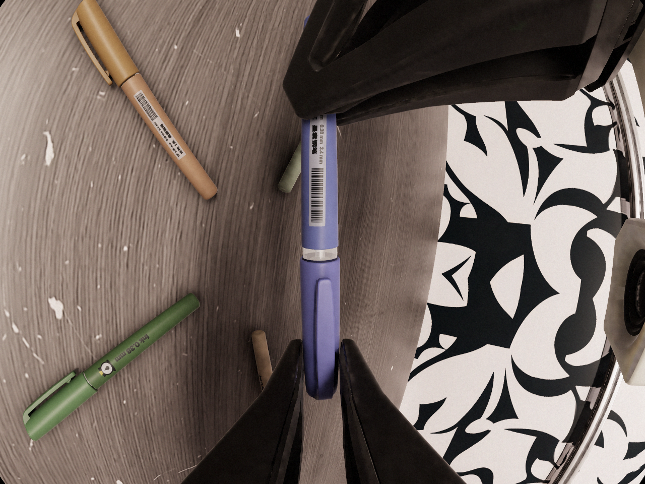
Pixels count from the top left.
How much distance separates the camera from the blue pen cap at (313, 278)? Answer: 8.3 cm
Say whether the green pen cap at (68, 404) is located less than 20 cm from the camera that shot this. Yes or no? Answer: yes
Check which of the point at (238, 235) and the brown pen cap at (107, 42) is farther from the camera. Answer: the point at (238, 235)
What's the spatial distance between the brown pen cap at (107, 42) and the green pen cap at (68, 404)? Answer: 17.7 cm
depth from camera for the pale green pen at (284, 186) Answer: 18.2 cm
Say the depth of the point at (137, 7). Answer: 8.8 cm
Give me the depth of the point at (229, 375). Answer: 17.1 cm
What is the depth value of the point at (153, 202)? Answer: 12.5 cm
